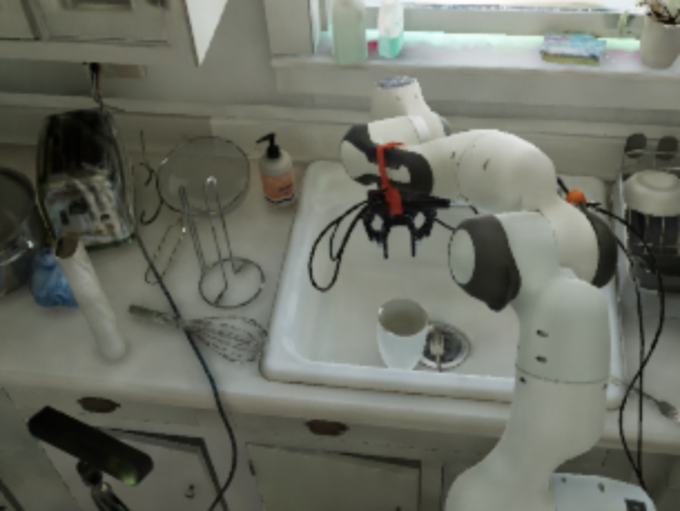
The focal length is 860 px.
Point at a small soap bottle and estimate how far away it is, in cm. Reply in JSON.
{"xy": [391, 16], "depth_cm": 162.0}
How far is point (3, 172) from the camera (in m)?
1.687
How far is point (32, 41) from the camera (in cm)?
136.4
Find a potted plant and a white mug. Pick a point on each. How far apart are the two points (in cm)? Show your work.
Potted plant: pixel (656, 47), depth ≈ 157.8 cm
White mug: pixel (395, 344), depth ≈ 162.6 cm
Gap in the image plane ≈ 72.8 cm
Depth gap = 162.6 - 157.8 = 4.8 cm
Distance = sqrt(gap in the image plane^2 + depth gap^2) = sqrt(72.8^2 + 4.8^2) = 73.0 cm
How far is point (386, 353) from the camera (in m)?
1.665
